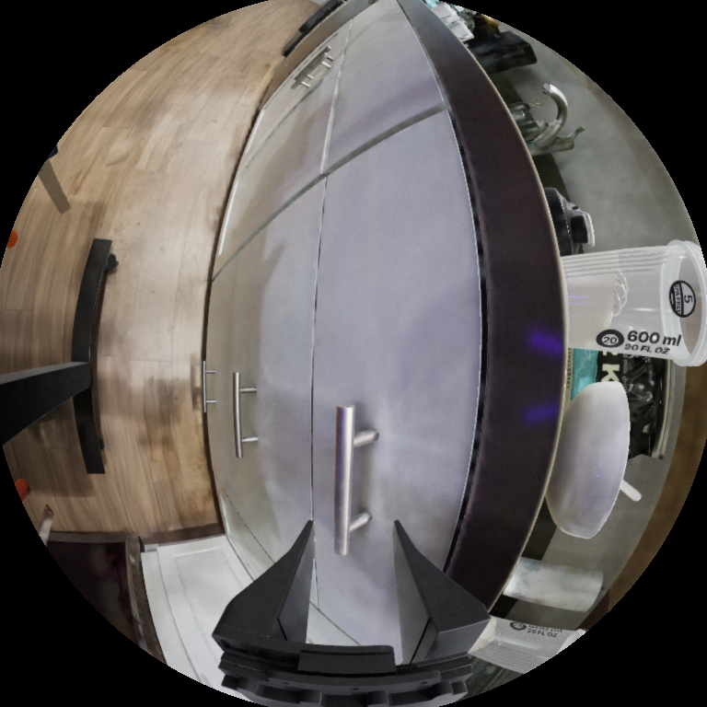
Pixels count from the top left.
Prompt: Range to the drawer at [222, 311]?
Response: Along the camera's viewing axis, the drawer at [222, 311] is 0.528 m out.

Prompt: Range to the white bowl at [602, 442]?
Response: Along the camera's viewing axis, the white bowl at [602, 442] is 0.115 m out.

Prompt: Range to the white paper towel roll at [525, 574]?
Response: Along the camera's viewing axis, the white paper towel roll at [525, 574] is 0.360 m out.

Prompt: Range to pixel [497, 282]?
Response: Along the camera's viewing axis, pixel [497, 282] is 0.110 m out.

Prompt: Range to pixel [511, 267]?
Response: Along the camera's viewing axis, pixel [511, 267] is 0.104 m out.

